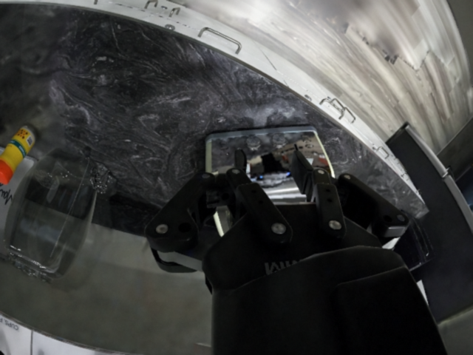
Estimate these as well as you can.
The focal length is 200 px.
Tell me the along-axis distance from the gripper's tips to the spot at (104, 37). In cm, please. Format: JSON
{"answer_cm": 21.0}

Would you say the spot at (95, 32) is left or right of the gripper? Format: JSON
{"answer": "left"}

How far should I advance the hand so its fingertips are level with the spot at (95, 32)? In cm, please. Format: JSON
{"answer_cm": 20.4}

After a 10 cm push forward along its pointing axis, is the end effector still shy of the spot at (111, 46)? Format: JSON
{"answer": true}

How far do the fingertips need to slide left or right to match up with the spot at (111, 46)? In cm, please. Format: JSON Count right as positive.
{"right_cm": -26.2}

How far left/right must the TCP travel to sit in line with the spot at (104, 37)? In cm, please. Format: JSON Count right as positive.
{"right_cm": -27.2}

